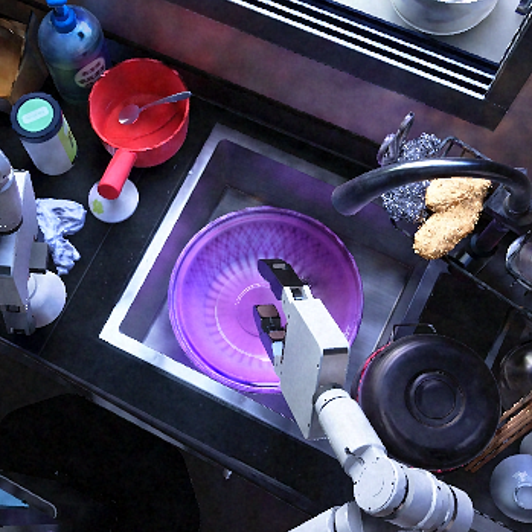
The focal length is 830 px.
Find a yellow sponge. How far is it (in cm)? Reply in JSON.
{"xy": [444, 197], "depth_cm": 112.3}
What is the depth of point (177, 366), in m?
1.39
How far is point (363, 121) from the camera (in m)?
1.34
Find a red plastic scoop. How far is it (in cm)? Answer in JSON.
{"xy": [171, 119], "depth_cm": 152.2}
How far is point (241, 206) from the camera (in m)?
1.67
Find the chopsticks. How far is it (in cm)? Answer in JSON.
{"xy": [531, 409], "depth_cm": 129.7}
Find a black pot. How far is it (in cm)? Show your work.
Pixel: (418, 397)
Endpoints: (371, 353), (484, 449)
Size in pixels = sqrt((484 - 371)^2 + (449 - 353)^2) = 148 px
Physical size ≈ 22.8 cm
Depth = focal length * physical size / size in pixels = 830 * 22.8 / 148 = 127.9 cm
